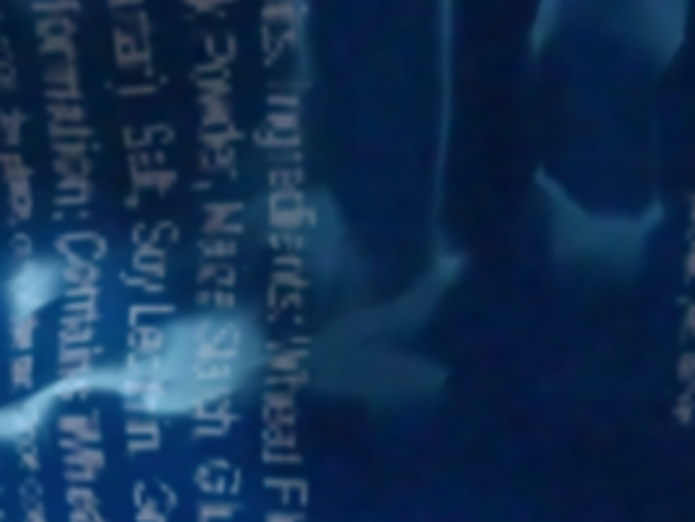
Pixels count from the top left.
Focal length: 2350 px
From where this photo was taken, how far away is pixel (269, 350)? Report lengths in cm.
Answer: Approx. 10cm.
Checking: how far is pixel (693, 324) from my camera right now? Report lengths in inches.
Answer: Approx. 4in.
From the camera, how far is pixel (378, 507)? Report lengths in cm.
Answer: Approx. 10cm.
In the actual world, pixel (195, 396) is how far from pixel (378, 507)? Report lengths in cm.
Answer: Approx. 1cm.
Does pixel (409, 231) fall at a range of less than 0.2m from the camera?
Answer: Yep.
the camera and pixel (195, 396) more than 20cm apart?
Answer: Nope.
